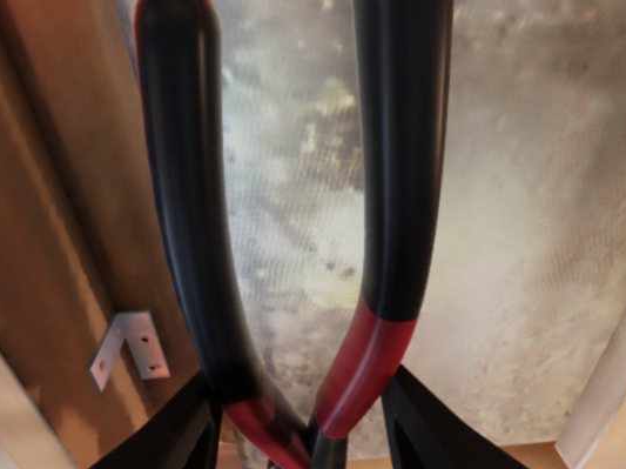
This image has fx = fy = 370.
fingertips to the small metal bracket at pixel [133, 326]: 8.0 cm
fingertips to the point at [294, 401]: 5.0 cm
fingertips to the point at [476, 1]: 10.1 cm
fingertips to the point at [328, 339]: 2.8 cm
